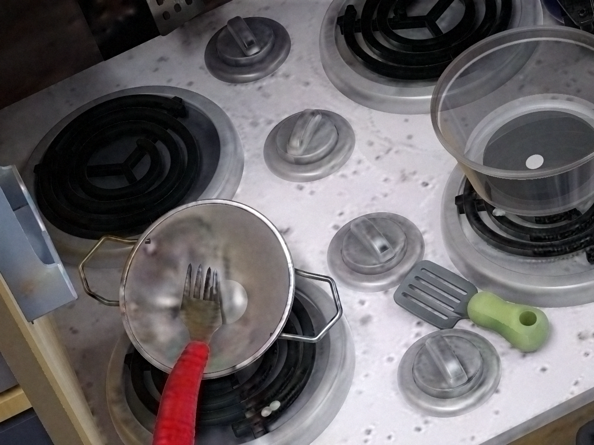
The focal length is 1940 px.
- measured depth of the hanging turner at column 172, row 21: 1.140 m
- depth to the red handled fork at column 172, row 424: 0.971 m
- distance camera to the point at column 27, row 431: 0.860 m
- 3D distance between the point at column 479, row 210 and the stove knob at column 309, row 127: 0.119 m
